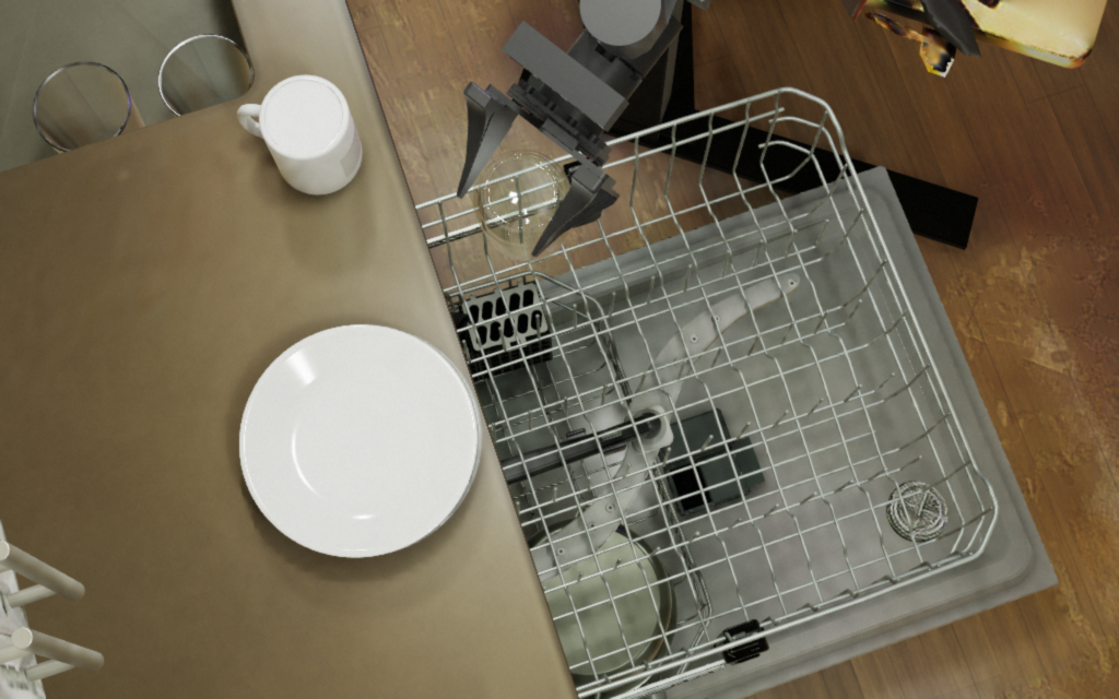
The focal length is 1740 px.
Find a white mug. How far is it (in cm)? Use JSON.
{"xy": [313, 154], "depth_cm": 149.9}
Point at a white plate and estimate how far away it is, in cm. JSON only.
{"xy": [367, 460], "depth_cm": 150.5}
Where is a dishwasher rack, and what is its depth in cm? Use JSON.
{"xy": [656, 386], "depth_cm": 190.5}
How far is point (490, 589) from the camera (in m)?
1.506
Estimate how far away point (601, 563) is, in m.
2.022
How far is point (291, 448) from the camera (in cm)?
150.6
